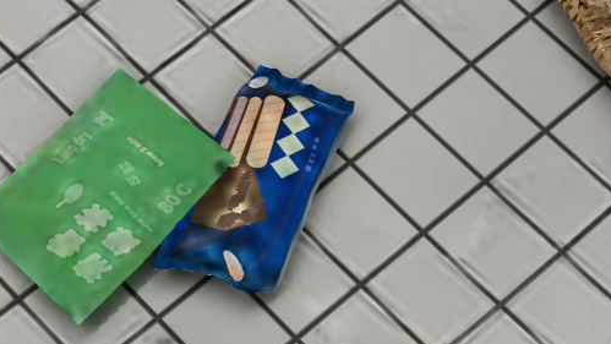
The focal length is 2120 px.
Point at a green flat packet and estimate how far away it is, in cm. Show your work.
Pixel: (113, 194)
Opposite edges: (23, 270), (179, 114)
Size in pixels = √((179 - 23)² + (270 - 114)²) = 221 px
Physical size ≈ 9.7 cm
Distance = focal length × physical size / size in pixels = 2120 × 9.7 / 221 = 93.0 cm
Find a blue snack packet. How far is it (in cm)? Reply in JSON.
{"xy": [244, 227], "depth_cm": 89.4}
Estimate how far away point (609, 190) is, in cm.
92.4
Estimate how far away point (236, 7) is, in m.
0.967
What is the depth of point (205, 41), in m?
0.959
